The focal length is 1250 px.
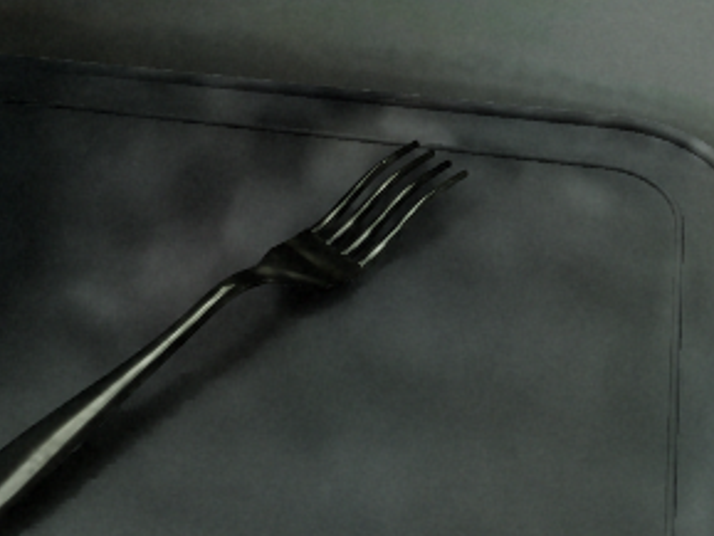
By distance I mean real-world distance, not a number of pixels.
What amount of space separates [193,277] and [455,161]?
0.277 ft

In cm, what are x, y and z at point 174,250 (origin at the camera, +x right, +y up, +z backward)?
(-5.2, 0.5, -35.6)

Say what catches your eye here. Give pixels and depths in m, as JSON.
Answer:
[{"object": "fork", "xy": [287, 268], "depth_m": 0.335}]

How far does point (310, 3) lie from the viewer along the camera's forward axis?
1.443 feet

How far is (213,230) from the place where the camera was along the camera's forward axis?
1.181ft

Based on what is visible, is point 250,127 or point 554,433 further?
point 250,127

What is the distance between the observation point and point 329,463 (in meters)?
0.30

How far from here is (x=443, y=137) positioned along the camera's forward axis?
1.239 ft

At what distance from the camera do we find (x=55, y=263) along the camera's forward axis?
1.174 ft

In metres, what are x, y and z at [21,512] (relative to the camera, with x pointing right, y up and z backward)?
(-0.081, -0.059, -0.298)

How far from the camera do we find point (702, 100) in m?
0.38

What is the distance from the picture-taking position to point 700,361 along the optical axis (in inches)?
12.10

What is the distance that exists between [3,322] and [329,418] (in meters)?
0.10

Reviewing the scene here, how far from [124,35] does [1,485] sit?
0.642ft

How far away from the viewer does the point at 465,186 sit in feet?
1.19

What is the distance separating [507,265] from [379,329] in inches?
1.58

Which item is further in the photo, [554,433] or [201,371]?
[201,371]

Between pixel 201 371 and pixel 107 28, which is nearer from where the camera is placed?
pixel 201 371
